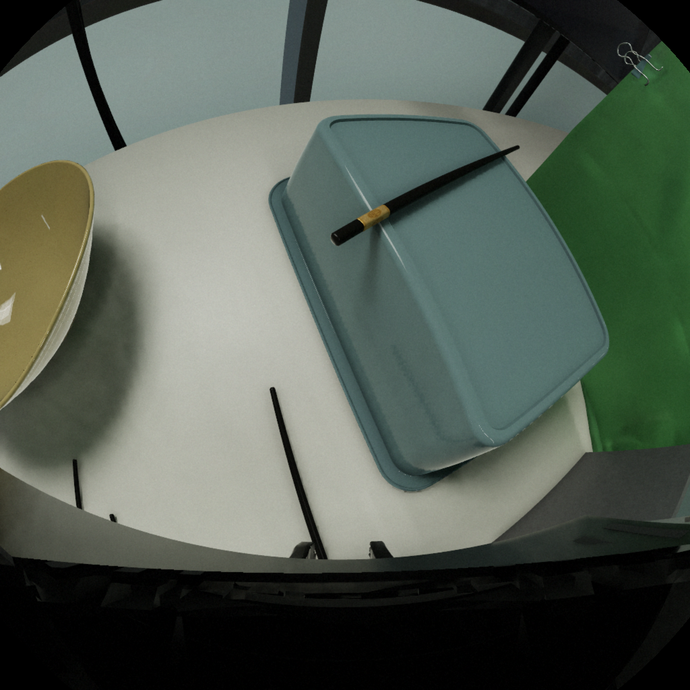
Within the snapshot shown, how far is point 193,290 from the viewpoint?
219 mm

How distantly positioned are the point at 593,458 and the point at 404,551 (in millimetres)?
222

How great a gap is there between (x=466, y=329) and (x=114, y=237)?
30.5 cm

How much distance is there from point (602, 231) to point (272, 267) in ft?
1.064

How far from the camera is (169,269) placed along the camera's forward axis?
0.220 meters

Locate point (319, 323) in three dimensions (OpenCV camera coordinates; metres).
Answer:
(-0.020, -0.016, 0.229)

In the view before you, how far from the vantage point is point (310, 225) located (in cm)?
21.5

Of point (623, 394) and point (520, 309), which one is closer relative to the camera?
point (520, 309)

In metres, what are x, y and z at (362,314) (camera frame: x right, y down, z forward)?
(0.011, -0.019, 0.190)

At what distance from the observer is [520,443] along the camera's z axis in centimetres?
23.8

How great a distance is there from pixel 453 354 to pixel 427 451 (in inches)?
2.57

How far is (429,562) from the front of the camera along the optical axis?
0.54 inches

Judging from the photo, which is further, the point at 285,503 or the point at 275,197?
the point at 275,197

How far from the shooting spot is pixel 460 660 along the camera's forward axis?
9mm

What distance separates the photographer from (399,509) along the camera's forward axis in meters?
0.204

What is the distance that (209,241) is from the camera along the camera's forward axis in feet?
0.766

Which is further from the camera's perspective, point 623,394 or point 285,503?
point 623,394

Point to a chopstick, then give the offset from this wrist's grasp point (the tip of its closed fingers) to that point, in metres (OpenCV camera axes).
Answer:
(307, 514), offset (-0.024, 0.022, 0.070)
